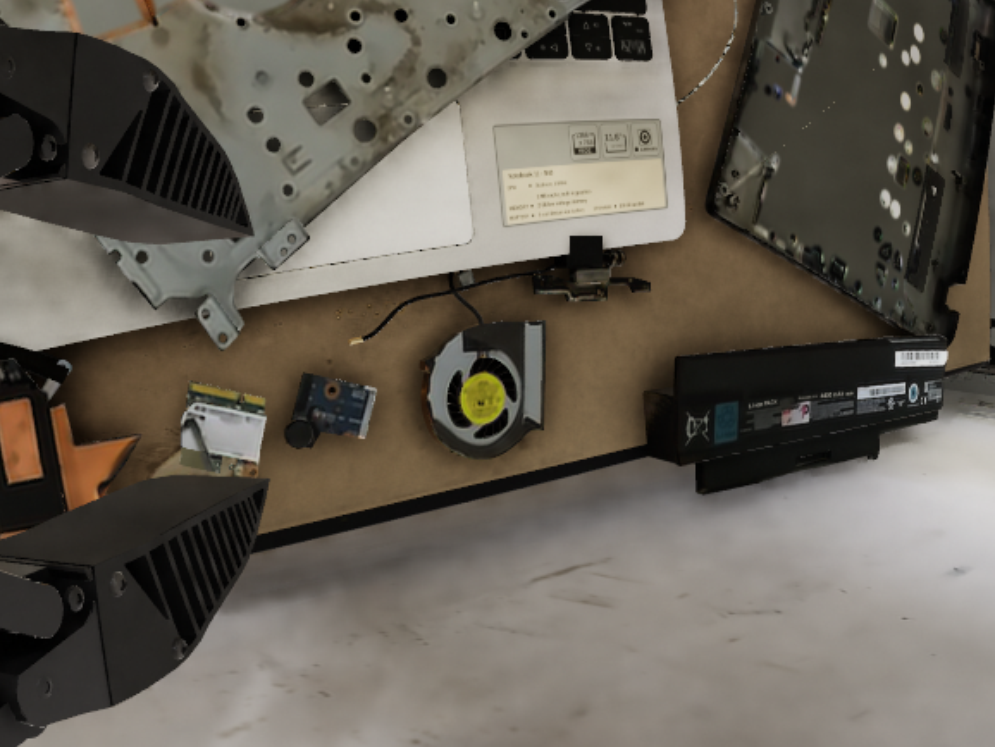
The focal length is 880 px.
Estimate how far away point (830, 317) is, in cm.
42.3
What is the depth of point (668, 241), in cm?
35.6
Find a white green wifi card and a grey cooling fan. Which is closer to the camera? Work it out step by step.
White green wifi card: at (216, 424), depth ≈ 25.9 cm
Grey cooling fan: at (479, 364), depth ≈ 30.6 cm
Comparison: 25.9 < 30.6
Closer to the camera: white green wifi card
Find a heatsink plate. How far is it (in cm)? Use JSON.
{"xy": [19, 460], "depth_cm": 22.0}
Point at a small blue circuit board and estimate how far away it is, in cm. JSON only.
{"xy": [334, 413], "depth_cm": 28.0}
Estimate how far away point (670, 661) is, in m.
0.240
